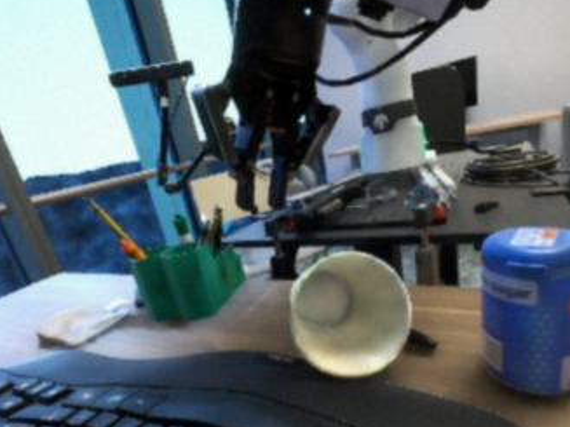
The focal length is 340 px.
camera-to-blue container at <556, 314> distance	188 millimeters.
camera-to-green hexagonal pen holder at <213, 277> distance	413 millimeters.
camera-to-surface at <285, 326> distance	345 millimeters.
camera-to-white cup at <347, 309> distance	332 millimeters.
